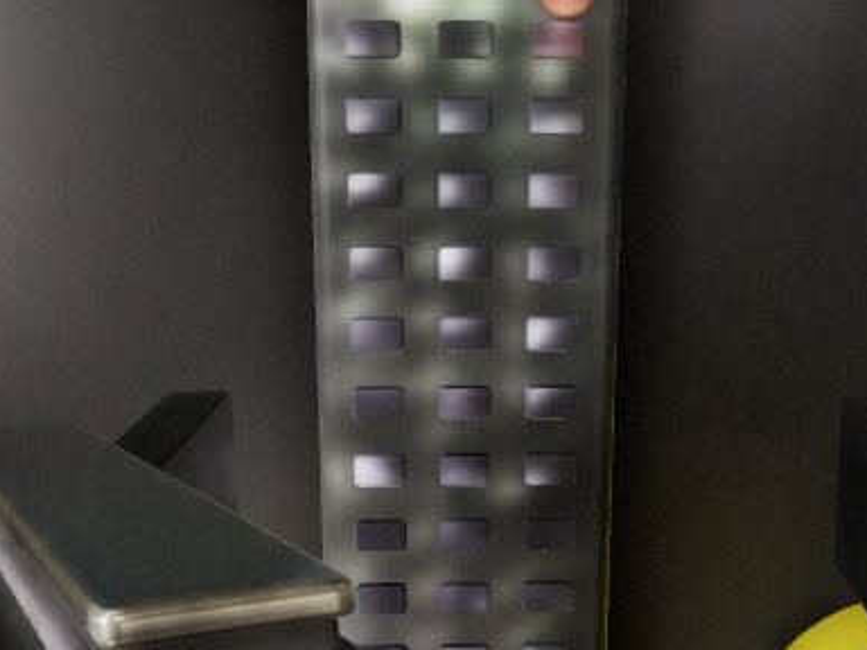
| fingers to pixel (244, 502) forward along the approach axis (centimeters) | 6 |
| Wrist image vertical direction from the tool axis for pixel (102, 267) | up |
| side offset from the fingertips to pixel (798, 357) (centimeters; count right as positive) | 5 |
| pixel (798, 357) camera depth (centimeters) | 20 |
| depth to pixel (102, 267) (centimeters) | 19 |
| pixel (244, 502) left/right of gripper | left |
